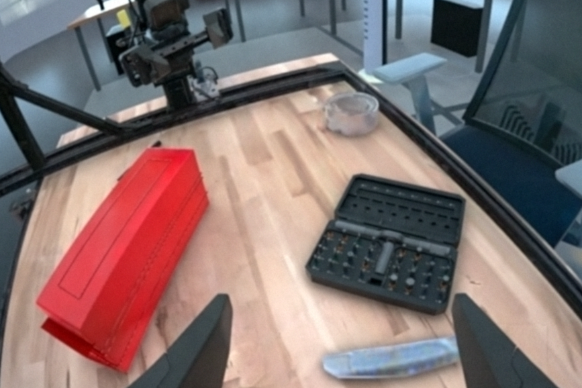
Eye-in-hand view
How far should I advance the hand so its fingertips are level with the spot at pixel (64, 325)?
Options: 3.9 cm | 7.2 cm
7.2 cm
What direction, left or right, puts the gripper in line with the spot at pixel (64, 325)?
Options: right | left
left
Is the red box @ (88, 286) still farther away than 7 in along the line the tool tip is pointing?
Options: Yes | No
No
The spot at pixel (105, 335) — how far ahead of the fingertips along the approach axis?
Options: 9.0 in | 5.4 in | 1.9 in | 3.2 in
3.2 in
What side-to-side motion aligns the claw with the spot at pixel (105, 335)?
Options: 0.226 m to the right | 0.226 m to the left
0.226 m to the left
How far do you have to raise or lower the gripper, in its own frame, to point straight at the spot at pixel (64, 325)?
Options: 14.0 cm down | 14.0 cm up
14.0 cm down
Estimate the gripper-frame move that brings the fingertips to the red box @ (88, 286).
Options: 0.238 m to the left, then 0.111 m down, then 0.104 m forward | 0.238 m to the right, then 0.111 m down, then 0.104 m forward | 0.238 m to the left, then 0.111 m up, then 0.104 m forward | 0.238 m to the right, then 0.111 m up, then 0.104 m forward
0.238 m to the left, then 0.111 m down, then 0.104 m forward
